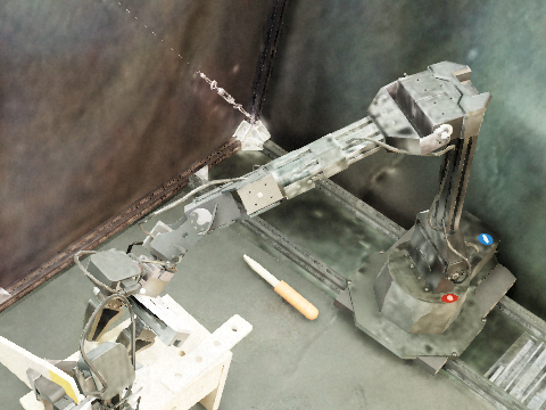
How far away does the screwdriver at (306, 305) sit from the point where this was shot?
Options: 2.91 meters | 1.43 meters
1.43 meters
What's the distance between the screwdriver at (306, 305) and the whitish strip at (221, 335)?
Options: 2.03 meters | 0.50 meters | 0.25 meters | 1.01 meters
0.25 meters
Need to know the nearer one: the spot at pixel (528, 316) or the whitish strip at (221, 335).
Options: the whitish strip at (221, 335) | the spot at pixel (528, 316)
the whitish strip at (221, 335)
Taking 3 meters as the threshold, is the spot at pixel (41, 370) beyond it from the camera?
Options: No | Yes
No
